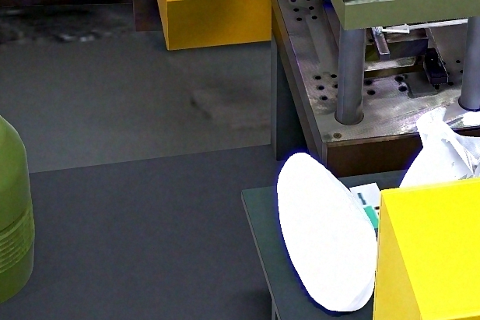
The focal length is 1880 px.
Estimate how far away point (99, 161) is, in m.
4.287
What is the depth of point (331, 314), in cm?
274.0
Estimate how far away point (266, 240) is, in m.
2.847
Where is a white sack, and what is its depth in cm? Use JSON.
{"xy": [312, 222], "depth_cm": 278.6}
